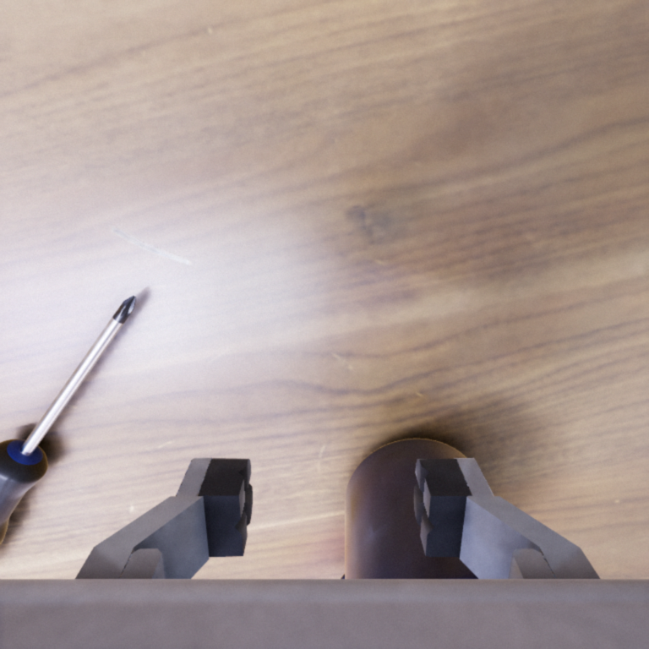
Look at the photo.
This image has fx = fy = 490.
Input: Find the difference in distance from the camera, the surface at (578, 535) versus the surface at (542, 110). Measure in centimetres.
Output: 6.8 cm
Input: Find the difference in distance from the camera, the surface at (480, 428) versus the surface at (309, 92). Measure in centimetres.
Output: 4.9 cm
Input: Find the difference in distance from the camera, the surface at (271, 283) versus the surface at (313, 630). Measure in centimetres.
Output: 16.6 cm
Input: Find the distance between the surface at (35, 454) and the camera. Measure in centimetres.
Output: 24.9 cm
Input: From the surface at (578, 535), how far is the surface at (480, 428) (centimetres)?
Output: 9.4 cm
